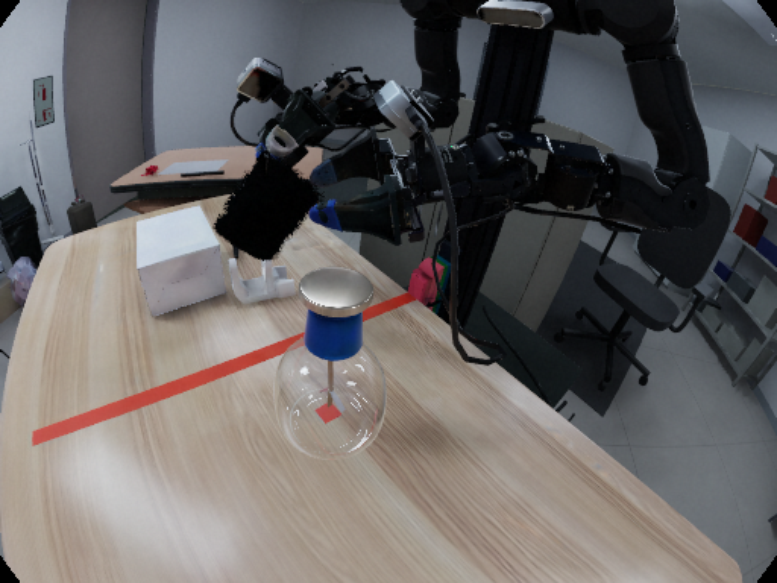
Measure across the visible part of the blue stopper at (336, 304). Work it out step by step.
Actual size ~ 6.2 cm
Opposite edges: (336, 267), (336, 360)
Size in the image = 360 - 267 = 93 px
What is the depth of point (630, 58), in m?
0.20
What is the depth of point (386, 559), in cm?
18.8
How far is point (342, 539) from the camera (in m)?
0.20
